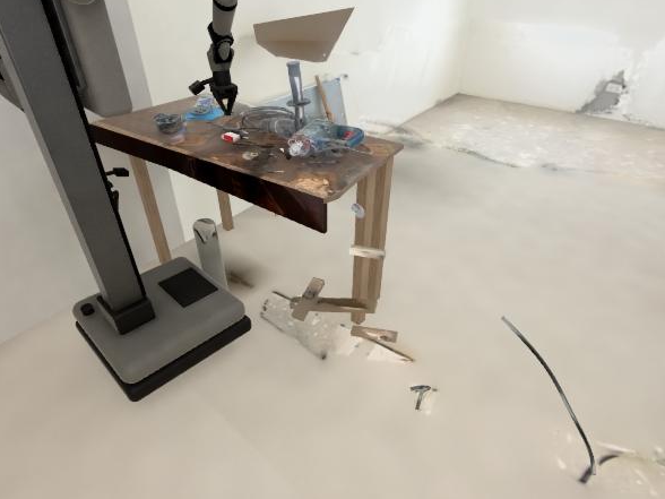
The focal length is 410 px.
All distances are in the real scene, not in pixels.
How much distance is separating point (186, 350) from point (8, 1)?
1038 millimetres

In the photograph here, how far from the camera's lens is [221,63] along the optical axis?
1.326 m

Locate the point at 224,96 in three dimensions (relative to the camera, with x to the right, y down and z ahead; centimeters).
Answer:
(-35.8, -50.2, 136.7)

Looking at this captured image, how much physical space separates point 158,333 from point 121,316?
0.428 ft

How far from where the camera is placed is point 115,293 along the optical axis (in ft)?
4.436

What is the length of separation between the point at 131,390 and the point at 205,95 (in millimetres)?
1323

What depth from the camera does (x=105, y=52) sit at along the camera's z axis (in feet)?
3.402

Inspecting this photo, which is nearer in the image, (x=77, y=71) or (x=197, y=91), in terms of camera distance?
(x=77, y=71)

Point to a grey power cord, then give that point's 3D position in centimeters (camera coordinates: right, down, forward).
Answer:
[244,135], at (-31.9, -41.2, 149.8)

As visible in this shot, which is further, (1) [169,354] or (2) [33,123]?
(1) [169,354]

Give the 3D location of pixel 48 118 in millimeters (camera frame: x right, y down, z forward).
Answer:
(-705, -324, 1033)

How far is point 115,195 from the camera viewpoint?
1.469 metres

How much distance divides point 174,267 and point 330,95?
1.616 meters

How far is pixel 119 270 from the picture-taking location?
132.9 centimetres

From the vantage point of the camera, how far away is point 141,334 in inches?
55.41

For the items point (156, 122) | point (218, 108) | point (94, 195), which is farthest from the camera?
point (218, 108)

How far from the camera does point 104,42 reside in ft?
3.369

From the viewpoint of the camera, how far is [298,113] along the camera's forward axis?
141.5cm

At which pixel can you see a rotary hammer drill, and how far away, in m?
(299, 142), 1.307 m
